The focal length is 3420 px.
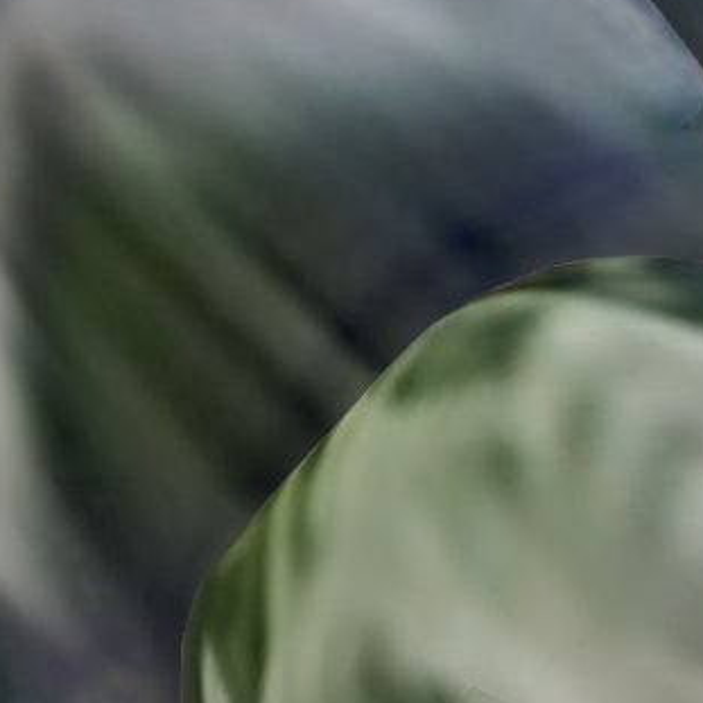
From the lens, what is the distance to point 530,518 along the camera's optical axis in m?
0.61

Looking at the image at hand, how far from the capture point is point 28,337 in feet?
2.37

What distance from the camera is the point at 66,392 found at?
0.72 meters

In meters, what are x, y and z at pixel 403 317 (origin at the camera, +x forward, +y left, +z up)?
(0.706, -0.011, 0.007)

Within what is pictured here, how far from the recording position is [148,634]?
0.71 m

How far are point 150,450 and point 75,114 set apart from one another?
74 mm

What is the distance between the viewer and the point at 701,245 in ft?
2.33

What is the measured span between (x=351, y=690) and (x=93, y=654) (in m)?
0.10

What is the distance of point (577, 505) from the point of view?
0.61 m

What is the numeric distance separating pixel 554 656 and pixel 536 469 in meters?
0.04

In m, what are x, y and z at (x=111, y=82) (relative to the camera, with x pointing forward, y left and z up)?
(0.725, 0.050, 0.057)

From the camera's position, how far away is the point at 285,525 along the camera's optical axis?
0.66 m

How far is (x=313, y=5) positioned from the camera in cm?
72.2

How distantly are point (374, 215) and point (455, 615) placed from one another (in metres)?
0.12

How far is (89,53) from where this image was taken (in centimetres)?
72.8

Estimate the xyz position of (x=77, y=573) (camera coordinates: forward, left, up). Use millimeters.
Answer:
(712, 56, -46)
